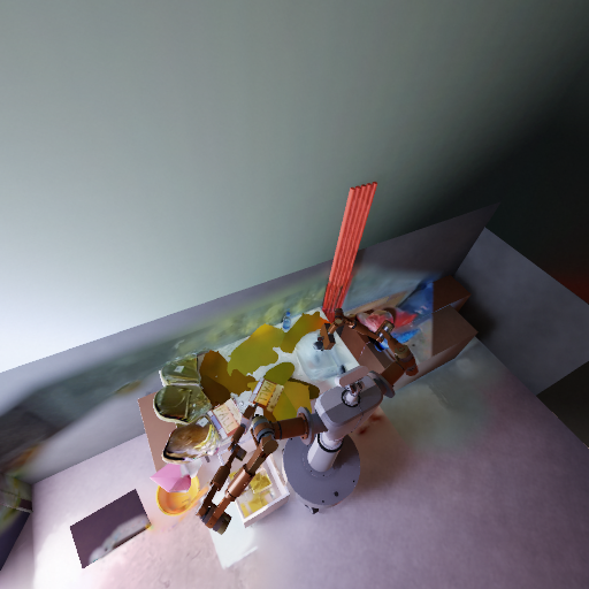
What's the depth of point 200,421 in this frame, in meters? Format: JSON
Answer: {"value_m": 1.90}
Any idea how far the red poles near 362,196 is from the card near 270,389, in meters? Format: JSON
Answer: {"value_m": 1.26}
How far is the card near 270,389 from where the picture was taken, in meters? Format: JSON
Answer: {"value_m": 2.05}
How far back from the lens is point 184,384, in meters? Format: JSON
Answer: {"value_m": 2.07}
how far is point 253,368 from point 200,421 in real life
[meters] Format: JSON
Answer: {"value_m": 0.47}
